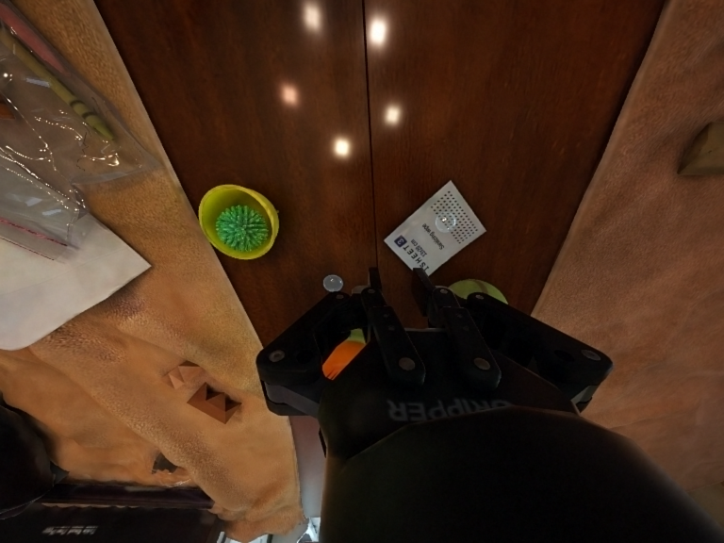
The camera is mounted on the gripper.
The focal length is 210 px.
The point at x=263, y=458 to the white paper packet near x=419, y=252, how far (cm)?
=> The segment joining the point at x=263, y=458 and the white paper packet near x=419, y=252 has a length of 45.3 centimeters.
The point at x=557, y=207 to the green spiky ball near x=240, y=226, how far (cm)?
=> The segment joining the point at x=557, y=207 and the green spiky ball near x=240, y=226 has a length of 29.1 centimeters.
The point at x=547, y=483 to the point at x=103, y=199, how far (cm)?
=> The segment joining the point at x=547, y=483 and the point at x=103, y=199 has a length of 30.2 centimeters.
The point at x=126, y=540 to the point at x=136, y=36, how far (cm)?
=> The segment joining the point at x=126, y=540 and the point at x=136, y=36 has a length of 76.9 centimeters.
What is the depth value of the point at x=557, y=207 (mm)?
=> The point at x=557, y=207 has a depth from the camera of 204 millimeters.
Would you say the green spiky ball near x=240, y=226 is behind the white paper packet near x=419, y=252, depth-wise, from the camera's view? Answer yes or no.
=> no
